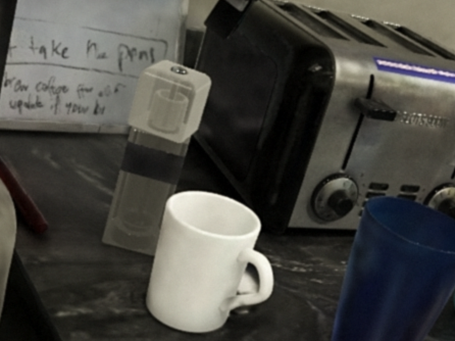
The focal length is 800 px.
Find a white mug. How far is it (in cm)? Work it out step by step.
Pixel: (207, 287)
Edges: (200, 332), (229, 198)
Size in the image = √((229 − 200)² + (332 − 198)²) = 137 px
True size ≈ 10.3 cm
Depth = focal length × true size / size in the image = 800 × 10.3 / 137 = 60.1 cm
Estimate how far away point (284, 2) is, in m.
0.89
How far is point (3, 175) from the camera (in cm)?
70.3
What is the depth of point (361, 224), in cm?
58.1
